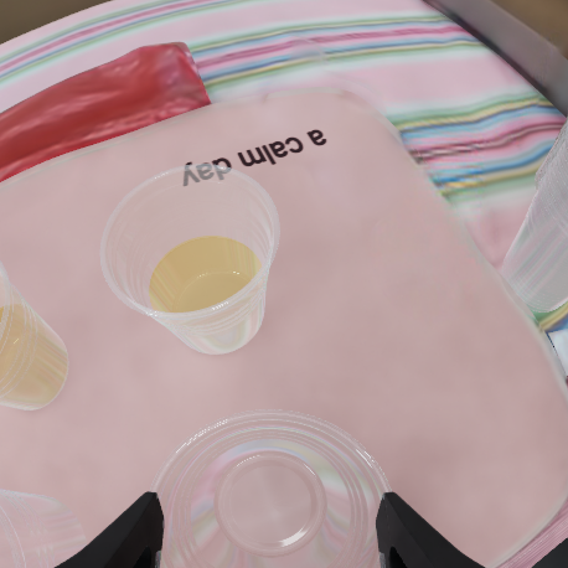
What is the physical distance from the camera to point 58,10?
39.1 cm

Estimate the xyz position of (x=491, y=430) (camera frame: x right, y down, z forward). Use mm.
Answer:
(104, 73, 169)

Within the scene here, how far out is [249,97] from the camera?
28.5 cm

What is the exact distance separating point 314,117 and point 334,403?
8.02 inches

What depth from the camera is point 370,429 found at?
6.78 inches

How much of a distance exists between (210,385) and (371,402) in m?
0.08

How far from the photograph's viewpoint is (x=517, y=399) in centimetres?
17.5

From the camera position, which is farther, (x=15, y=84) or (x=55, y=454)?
(x=15, y=84)

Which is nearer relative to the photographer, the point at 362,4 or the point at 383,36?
the point at 383,36

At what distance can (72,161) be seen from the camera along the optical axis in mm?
257

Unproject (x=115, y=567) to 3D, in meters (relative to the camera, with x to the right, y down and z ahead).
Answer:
(-0.033, 0.056, 0.059)

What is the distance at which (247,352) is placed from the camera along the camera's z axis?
0.19m

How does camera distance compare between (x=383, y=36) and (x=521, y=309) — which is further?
(x=383, y=36)

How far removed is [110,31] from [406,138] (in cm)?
34.7

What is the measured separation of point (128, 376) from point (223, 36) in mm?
322

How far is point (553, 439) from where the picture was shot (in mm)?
165

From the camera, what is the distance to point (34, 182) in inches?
9.79
